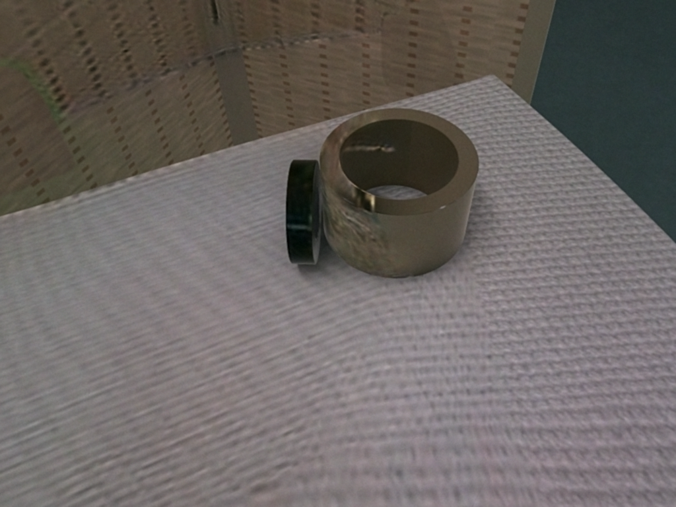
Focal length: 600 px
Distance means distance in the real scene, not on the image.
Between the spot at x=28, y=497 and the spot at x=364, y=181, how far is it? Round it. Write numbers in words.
eleven inches
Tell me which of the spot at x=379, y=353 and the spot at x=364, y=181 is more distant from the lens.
the spot at x=364, y=181
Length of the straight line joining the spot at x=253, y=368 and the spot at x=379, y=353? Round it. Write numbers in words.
three inches
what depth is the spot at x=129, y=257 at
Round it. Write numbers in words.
sixteen inches
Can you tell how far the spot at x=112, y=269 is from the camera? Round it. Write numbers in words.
sixteen inches
